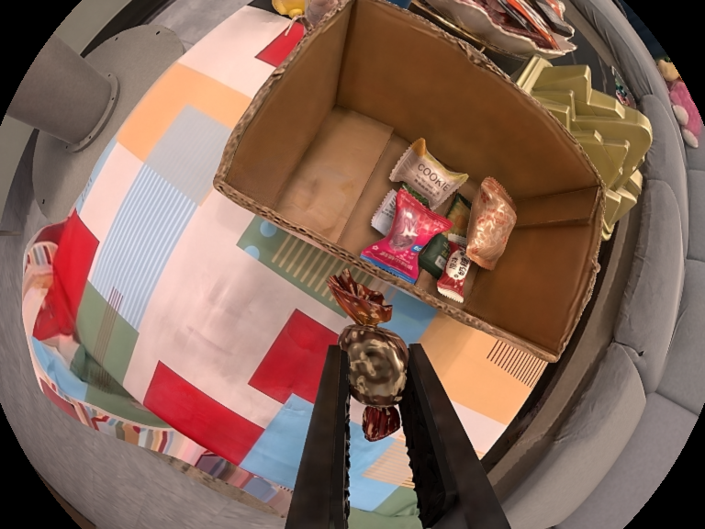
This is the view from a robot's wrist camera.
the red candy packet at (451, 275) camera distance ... 9.0 inches
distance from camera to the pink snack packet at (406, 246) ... 8.7 inches
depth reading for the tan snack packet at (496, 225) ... 8.2 inches
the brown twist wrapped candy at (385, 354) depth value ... 2.8 inches
